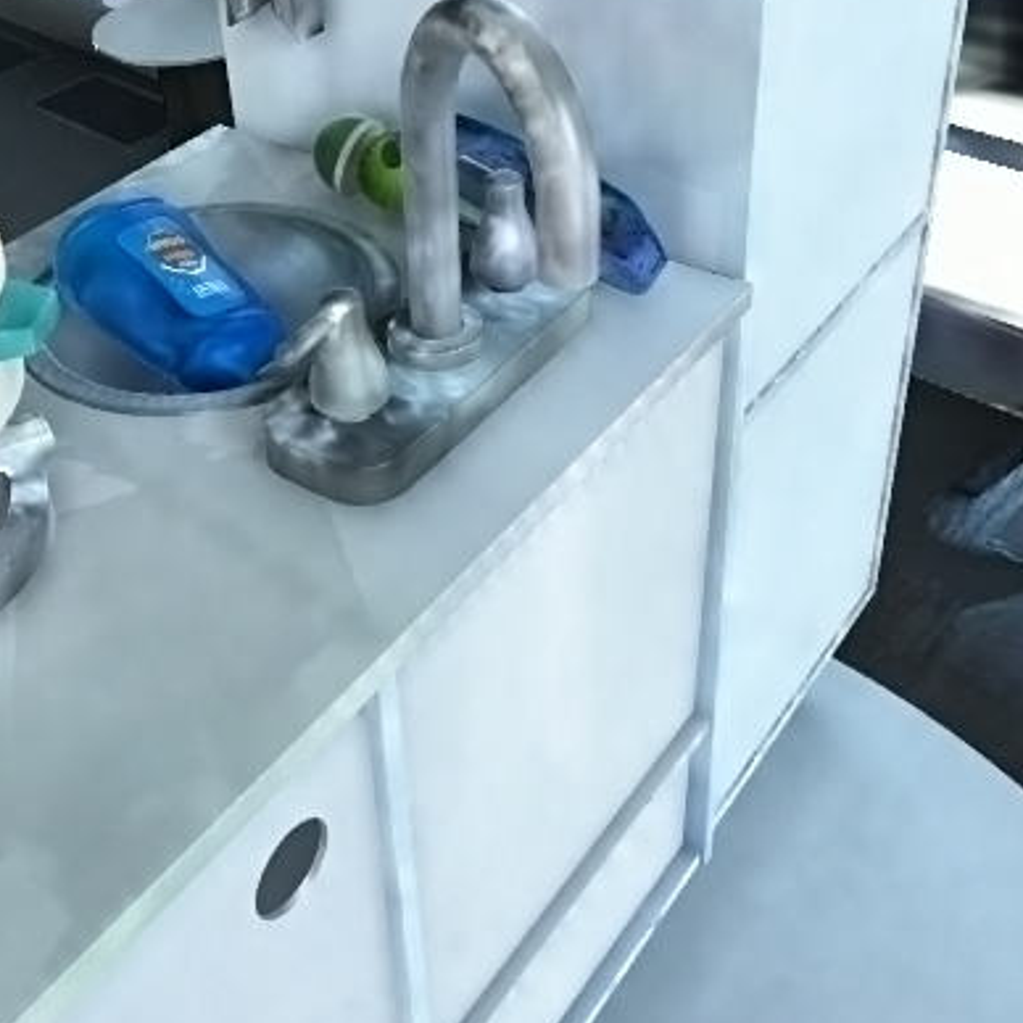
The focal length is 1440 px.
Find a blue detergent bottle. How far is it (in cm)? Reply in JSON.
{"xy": [191, 307], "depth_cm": 59.7}
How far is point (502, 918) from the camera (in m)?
0.617
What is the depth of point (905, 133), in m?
0.731
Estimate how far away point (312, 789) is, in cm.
45.0
